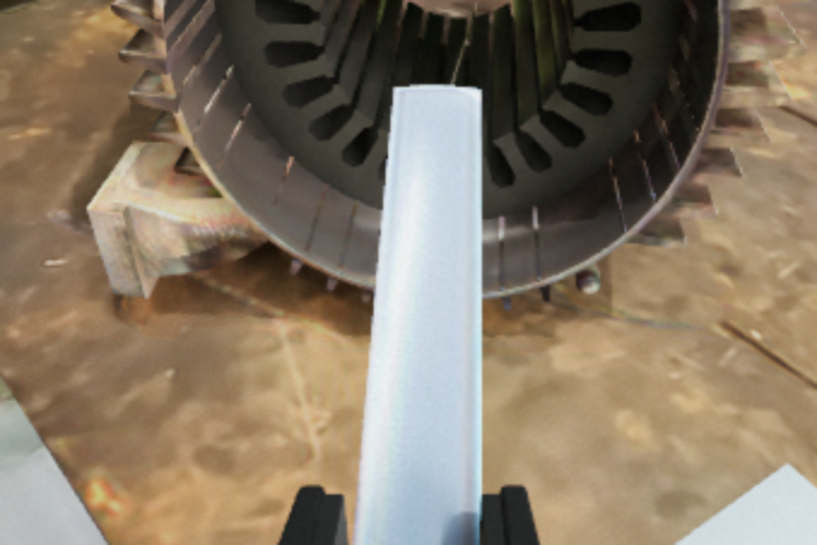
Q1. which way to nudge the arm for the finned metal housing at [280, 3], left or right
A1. left

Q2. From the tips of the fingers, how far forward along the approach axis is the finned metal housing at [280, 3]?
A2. 14.3 cm

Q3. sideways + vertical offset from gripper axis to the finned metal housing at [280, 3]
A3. left 4.4 cm, up 7.2 cm

